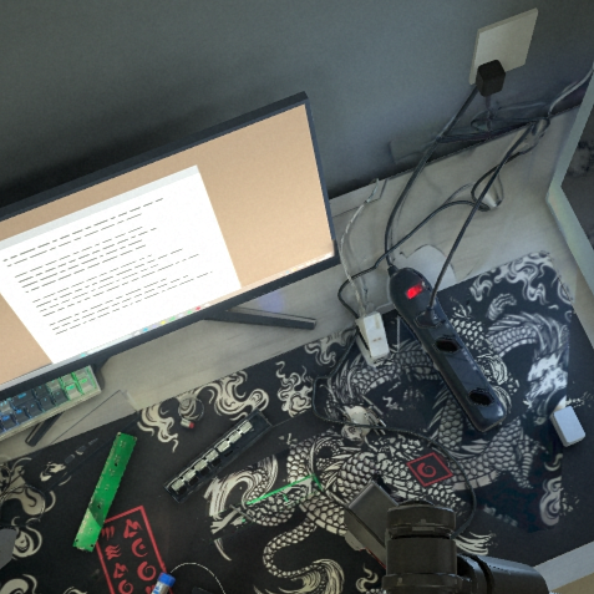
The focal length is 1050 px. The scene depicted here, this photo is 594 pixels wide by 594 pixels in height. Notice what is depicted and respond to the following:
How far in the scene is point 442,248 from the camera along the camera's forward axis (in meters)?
1.494

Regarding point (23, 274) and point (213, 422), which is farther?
point (213, 422)

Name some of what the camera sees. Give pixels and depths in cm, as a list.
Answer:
- green circuit board (92, 529): 136.8 cm
- computer monitor (213, 223): 123.6 cm
- black power strip (437, 333): 140.7 cm
- long black tray (217, 450): 141.0 cm

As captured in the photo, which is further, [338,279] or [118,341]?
[338,279]

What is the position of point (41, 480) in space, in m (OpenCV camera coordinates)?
(-0.344, 0.247, 1.414)

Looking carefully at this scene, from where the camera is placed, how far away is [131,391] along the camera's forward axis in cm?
145.1

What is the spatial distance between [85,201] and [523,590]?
0.600m

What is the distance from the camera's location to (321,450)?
4.604 ft

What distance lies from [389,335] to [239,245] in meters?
0.282

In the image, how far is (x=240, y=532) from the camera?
1.373 metres

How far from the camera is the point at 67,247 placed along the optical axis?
1.176 metres

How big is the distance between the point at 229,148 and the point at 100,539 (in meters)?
0.568

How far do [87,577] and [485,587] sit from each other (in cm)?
65.7

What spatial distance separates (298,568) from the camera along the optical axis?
1352 mm

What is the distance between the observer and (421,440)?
1.399 meters

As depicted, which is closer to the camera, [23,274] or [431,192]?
[23,274]

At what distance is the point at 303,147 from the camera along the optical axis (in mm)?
1187

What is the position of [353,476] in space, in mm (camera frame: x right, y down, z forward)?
(75, 240, 1389)
